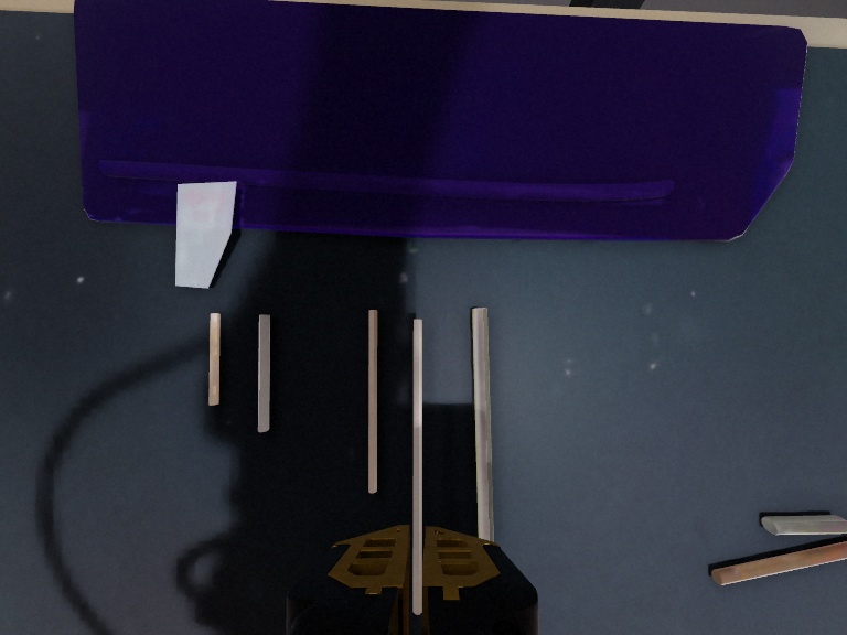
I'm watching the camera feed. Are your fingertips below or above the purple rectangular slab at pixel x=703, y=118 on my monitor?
In the picture, the fingertips are below the purple rectangular slab at pixel x=703, y=118.

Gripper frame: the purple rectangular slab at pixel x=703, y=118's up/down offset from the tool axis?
It's 195 millimeters up.

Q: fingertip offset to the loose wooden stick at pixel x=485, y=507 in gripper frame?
32 millimeters right, 8 millimeters up and 12 millimeters forward in the gripper frame.

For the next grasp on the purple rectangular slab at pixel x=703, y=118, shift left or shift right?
For the purple rectangular slab at pixel x=703, y=118, it's right.

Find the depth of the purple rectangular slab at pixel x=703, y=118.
Close to 142 millimeters.

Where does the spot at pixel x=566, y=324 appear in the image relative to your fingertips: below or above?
In the image, the spot at pixel x=566, y=324 is above the fingertips.

